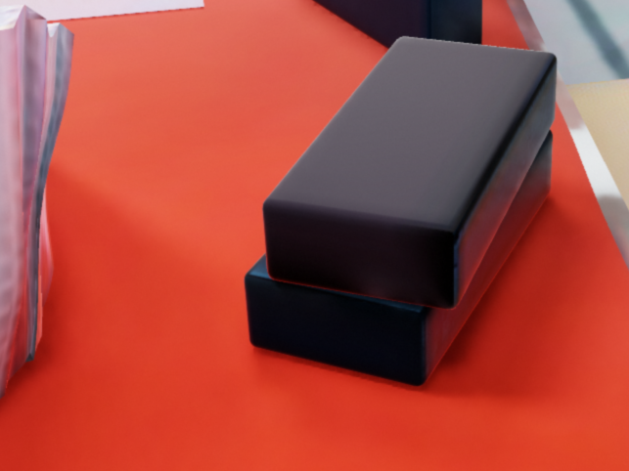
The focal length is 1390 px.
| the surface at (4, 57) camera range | 445 millimeters |
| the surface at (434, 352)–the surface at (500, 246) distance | 72 millimeters |
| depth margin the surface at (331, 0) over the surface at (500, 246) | 247 millimeters |
